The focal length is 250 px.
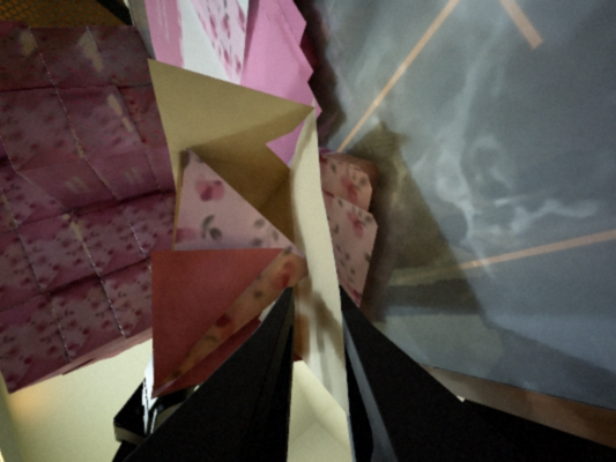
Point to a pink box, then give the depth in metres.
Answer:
(2, 54), 0.375 metres

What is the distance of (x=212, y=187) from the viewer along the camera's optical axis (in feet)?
0.413

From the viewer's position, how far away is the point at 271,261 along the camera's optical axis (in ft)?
0.392

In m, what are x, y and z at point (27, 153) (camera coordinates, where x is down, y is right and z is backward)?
(-0.102, -0.365, -0.348)

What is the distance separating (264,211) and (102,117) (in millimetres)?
361

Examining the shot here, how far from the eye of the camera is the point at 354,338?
0.066m

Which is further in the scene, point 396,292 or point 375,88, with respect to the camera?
point 396,292

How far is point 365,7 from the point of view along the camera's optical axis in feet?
0.303

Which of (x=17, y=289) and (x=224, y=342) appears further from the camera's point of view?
(x=17, y=289)

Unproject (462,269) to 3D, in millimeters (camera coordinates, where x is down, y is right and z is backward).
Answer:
(16, 65, -99)

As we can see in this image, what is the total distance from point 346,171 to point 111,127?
430 millimetres

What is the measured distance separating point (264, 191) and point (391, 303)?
11.5 cm

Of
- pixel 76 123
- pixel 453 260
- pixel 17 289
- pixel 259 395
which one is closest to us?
pixel 259 395

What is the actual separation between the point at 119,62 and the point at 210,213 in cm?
47.8

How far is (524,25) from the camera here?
0.059m

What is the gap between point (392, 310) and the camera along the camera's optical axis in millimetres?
149

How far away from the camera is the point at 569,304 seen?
7.3 cm

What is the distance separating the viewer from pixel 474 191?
0.084 meters
